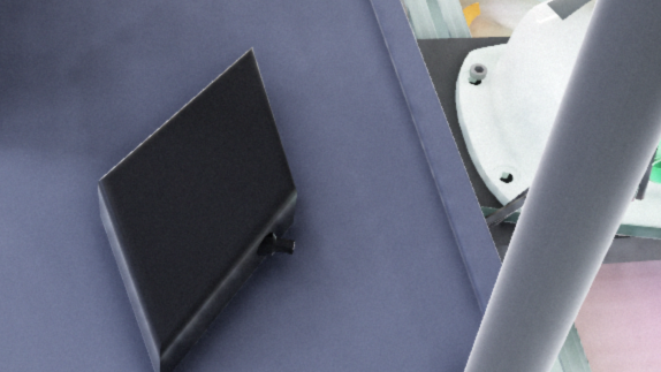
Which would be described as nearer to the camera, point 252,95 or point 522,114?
point 252,95

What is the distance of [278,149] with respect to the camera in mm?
454

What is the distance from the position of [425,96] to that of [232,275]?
0.520 ft

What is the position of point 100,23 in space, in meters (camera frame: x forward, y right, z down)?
(0.538, -0.118, -0.083)

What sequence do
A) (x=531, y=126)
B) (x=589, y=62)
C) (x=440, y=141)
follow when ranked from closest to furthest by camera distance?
(x=589, y=62) → (x=440, y=141) → (x=531, y=126)

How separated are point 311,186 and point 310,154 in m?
0.019

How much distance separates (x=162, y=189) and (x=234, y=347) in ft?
0.233

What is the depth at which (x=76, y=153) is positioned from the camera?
47.9 centimetres

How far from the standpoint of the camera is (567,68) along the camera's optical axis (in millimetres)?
572

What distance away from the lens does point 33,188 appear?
18.22 inches

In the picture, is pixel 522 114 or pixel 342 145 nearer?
pixel 342 145

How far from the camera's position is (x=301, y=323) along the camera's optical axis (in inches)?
17.00

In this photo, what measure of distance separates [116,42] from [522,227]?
11.09 inches

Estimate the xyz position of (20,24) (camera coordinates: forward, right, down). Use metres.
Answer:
(0.531, -0.157, -0.081)

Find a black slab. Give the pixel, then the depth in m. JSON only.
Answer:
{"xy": [153, 212], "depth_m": 0.424}

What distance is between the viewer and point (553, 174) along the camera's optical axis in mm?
294

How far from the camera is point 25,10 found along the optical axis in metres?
0.538

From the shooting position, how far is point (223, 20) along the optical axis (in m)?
0.550
